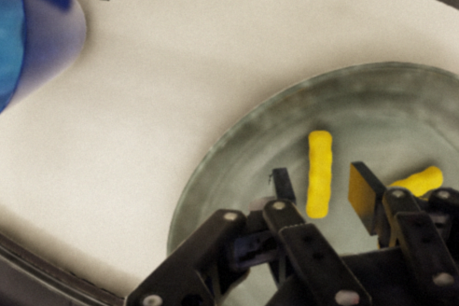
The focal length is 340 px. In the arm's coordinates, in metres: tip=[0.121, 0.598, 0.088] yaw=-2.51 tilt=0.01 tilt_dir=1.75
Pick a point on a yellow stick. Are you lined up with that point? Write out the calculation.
Yellow stick: at (322, 155)
Where the gripper would land: (312, 170)
Error right in the image ≈ 0.005 m
Error up in the image ≈ 0.010 m
Image right, in the arm's axes = (cos(yaw), sin(yaw)) = (cos(-2.51), sin(-2.51)) = (-0.807, -0.590)
Image up, in the arm's axes = (-sin(yaw), cos(yaw)) = (0.590, -0.807)
Move = error right × image right + error up × image up = 0.005 × (-0.807, -0.590) + 0.010 × (0.590, -0.807) = (0.002, -0.011) m
New position = tip + move = (0.121, 0.598) + (0.002, -0.011) = (0.123, 0.587) m
Distance to move = √(0.002² + (-0.011)²) = 0.011 m
Lined up (within 0.02 m)? 0.011 < 0.02, so yes
